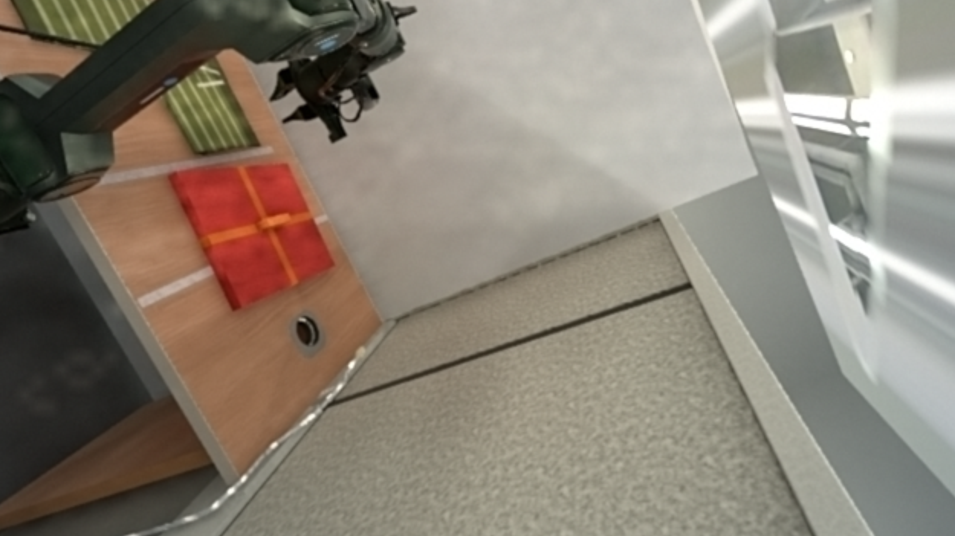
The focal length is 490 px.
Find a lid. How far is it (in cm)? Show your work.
Location: (271, 208)
Opposite edges: (226, 167), (283, 288)
Span in pixels = sqrt((283 - 226)^2 + (288 - 167)^2) = 134 px
Actual span: about 21.6 cm
Depth = focal length * actual span / span in pixels = 490 * 21.6 / 134 = 79.0 cm
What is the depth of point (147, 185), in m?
0.669
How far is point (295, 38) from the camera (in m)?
0.363
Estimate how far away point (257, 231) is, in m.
0.791
